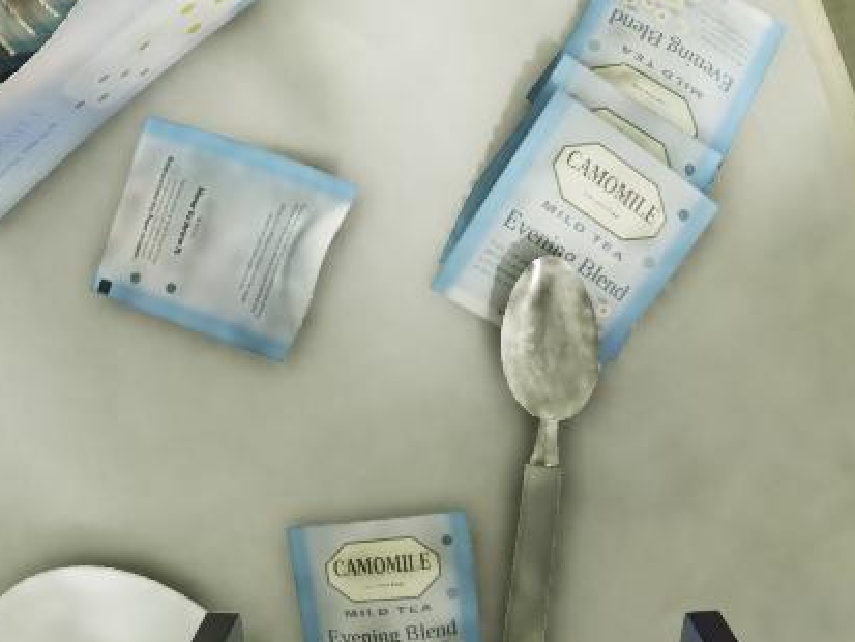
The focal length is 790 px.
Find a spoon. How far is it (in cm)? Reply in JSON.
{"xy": [533, 367], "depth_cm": 26.0}
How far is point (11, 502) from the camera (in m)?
0.273
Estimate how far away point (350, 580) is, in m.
0.274
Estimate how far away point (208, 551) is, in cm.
27.7
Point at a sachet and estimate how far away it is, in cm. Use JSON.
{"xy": [628, 21], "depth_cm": 23.8}
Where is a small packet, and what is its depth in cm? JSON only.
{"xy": [216, 249], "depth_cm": 25.2}
